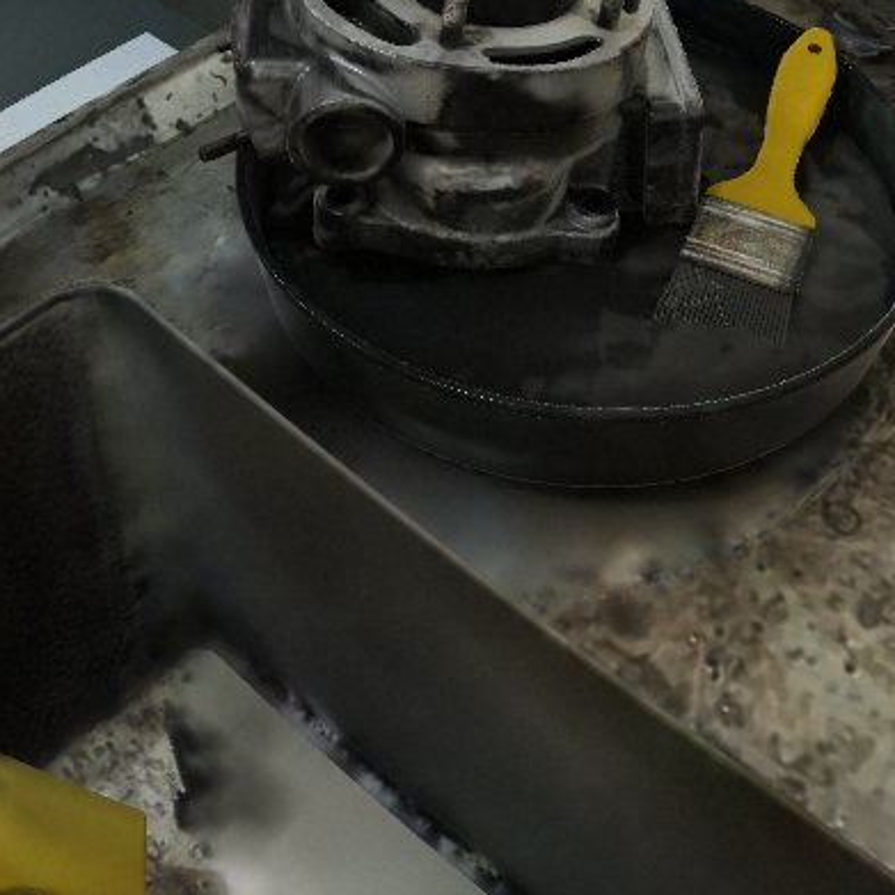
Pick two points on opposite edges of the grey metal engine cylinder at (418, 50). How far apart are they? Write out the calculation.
Physical span ≈ 17.1 cm
Edge pixels: (229, 26), (698, 87)
Span in pixels = sqrt((698 - 229)^2 + (87 - 26)^2) = 473 px
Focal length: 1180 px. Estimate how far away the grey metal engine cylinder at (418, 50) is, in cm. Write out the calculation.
Depth = focal length * physical span / span in pixels = 1180 * 17.1 / 473 = 42.7 cm
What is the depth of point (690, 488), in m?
0.41
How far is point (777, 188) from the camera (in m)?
0.46
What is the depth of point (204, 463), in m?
0.50
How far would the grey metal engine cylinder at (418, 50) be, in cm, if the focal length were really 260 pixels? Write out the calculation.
Depth = focal length * physical span / span in pixels = 260 * 17.1 / 473 = 9.4 cm
